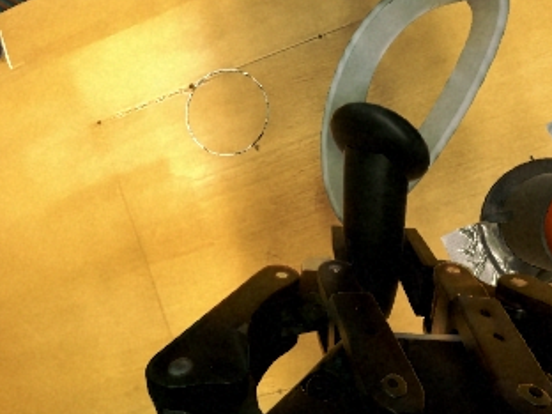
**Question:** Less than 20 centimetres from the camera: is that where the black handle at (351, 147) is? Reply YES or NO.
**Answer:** YES

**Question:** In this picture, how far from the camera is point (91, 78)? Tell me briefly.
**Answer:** I'd estimate 37.7 centimetres.

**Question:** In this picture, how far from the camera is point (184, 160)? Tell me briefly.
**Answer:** The depth is 36.0 centimetres.

